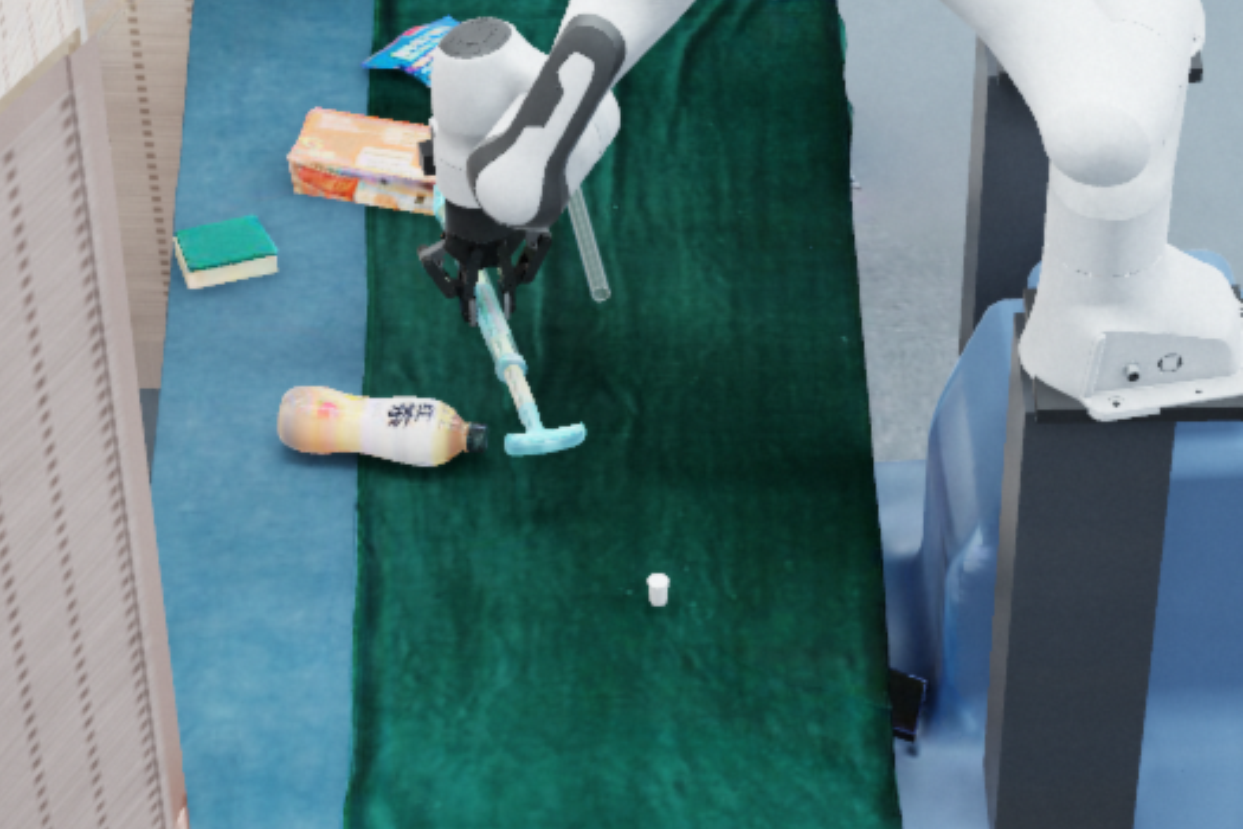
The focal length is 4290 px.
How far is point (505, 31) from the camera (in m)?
4.01
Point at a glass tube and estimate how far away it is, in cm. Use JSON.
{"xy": [593, 264], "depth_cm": 440.4}
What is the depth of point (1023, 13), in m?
3.69
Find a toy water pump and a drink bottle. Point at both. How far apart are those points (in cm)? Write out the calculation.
Toy water pump: pixel (496, 325), depth ~ 421.2 cm
Drink bottle: pixel (332, 425), depth ~ 419.5 cm
Offset across the image ~ 18.7 cm
Depth offset = 421.2 - 419.5 = 1.7 cm
Total distance = sqrt(offset across the image**2 + depth offset**2) = sqrt(18.7**2 + 1.7**2) = 18.8 cm
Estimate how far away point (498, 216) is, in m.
3.97
